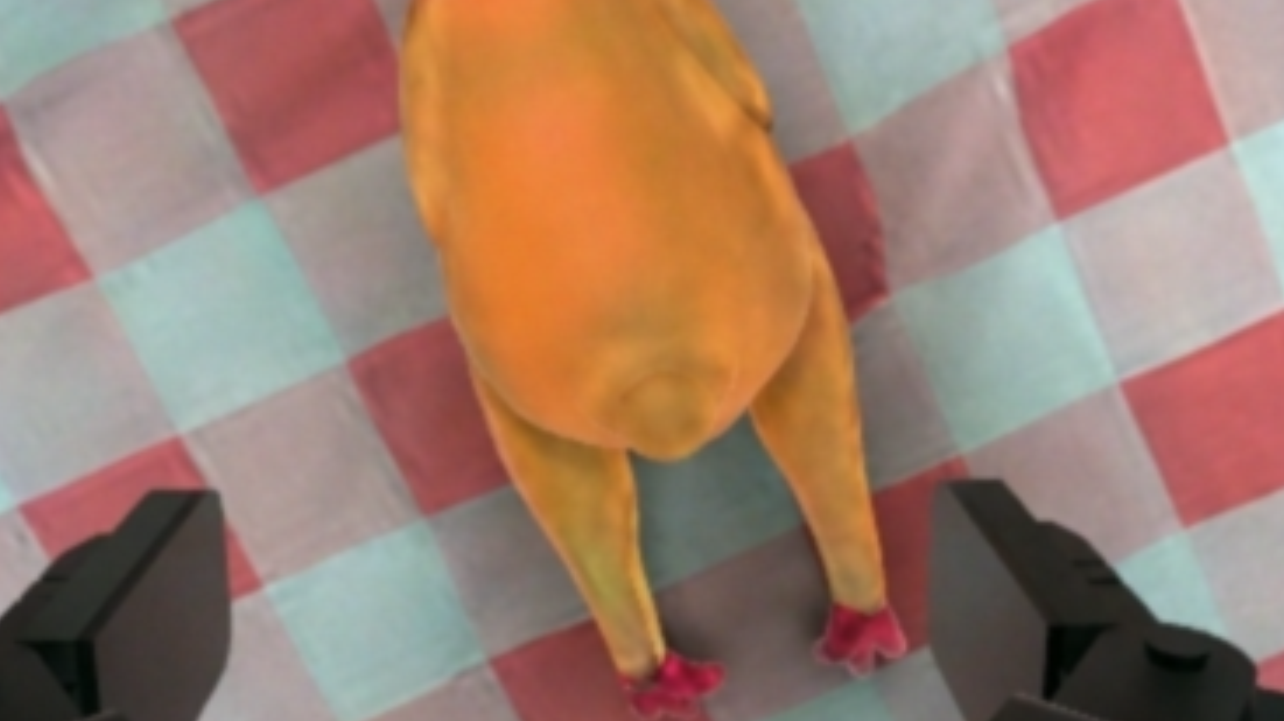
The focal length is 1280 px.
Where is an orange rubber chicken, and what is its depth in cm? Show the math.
Location: (697, 271)
Opposite edges: (444, 288), (786, 171)
Apparent size = sqrt((786 - 444)^2 + (288 - 171)^2) = 361 px
True size: about 6.6 cm
Distance = focal length * true size / apparent size = 1280 * 6.6 / 361 = 23.4 cm
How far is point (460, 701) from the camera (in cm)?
30.4
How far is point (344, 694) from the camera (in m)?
0.303
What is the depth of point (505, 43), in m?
0.216
